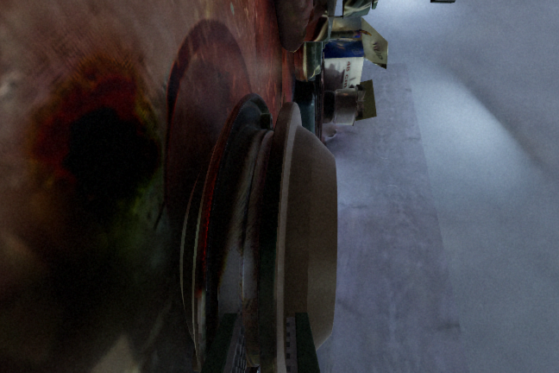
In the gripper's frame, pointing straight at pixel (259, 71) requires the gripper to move up.
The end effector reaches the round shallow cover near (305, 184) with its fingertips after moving 1.6 cm to the right, 5.0 cm up and 4.2 cm forward.
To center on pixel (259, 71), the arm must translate left.
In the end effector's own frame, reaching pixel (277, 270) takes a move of 0.4 cm to the right, 2.6 cm up and 0.8 cm forward.
